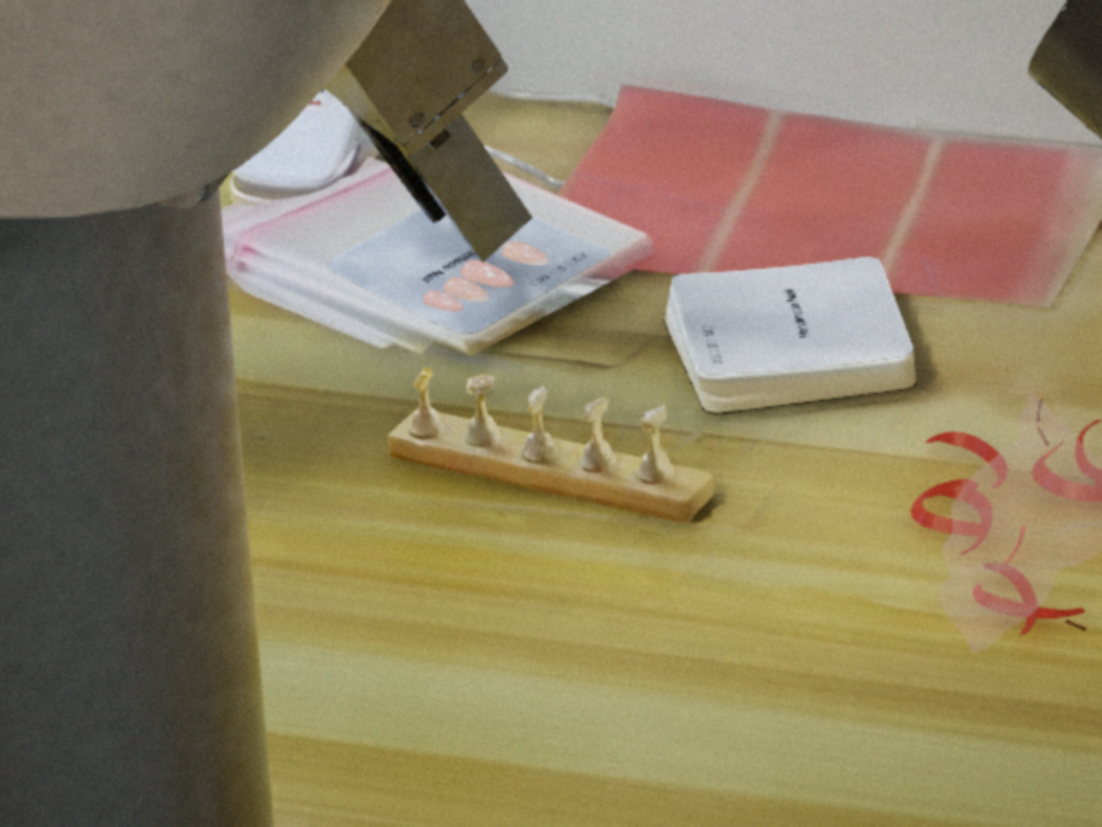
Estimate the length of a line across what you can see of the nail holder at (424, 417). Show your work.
Real size: about 2.5 cm
Edges: (426, 367), (426, 440)
Size in pixels = 440 - 367 = 73 px
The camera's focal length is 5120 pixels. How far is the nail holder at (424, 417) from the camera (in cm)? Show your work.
Depth = focal length * real size / size in pixels = 5120 * 2.5 / 73 = 175.3 cm
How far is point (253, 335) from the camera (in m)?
1.807
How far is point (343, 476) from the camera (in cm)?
171.6
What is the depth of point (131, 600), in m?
1.122
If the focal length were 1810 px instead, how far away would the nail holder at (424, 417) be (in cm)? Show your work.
Depth = focal length * real size / size in pixels = 1810 * 2.5 / 73 = 62.0 cm
